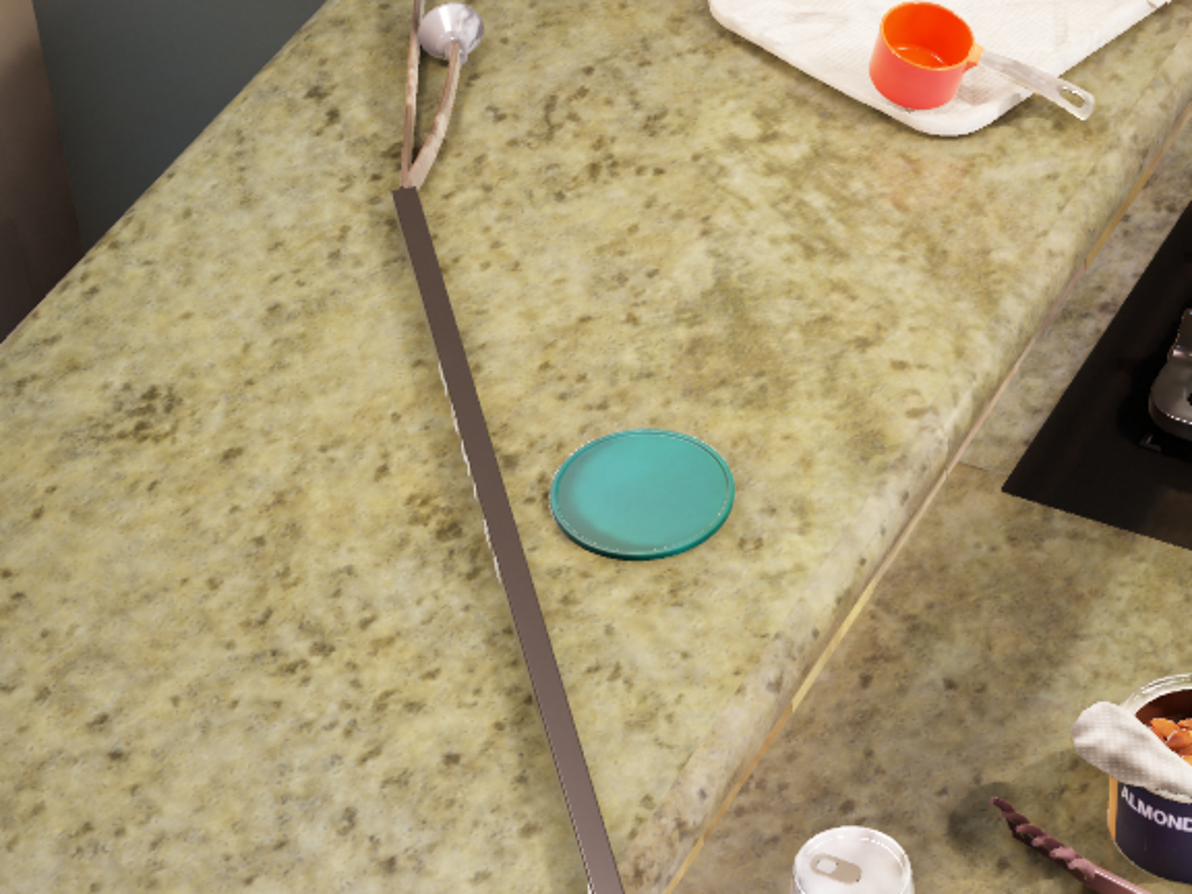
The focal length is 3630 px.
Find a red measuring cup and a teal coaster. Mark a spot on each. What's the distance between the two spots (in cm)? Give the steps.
Red measuring cup: pixel (907, 75), depth ≈ 196.7 cm
Teal coaster: pixel (599, 497), depth ≈ 179.9 cm
Offset across the image ≈ 28.7 cm
Depth offset = 196.7 − 179.9 = 16.8 cm
Straight-line distance = √(offset across the image² + depth offset²) = √(28.7² + 16.8²) = 33.3 cm
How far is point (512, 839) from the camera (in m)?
1.645
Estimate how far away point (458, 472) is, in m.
1.829
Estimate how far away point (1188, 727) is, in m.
1.821
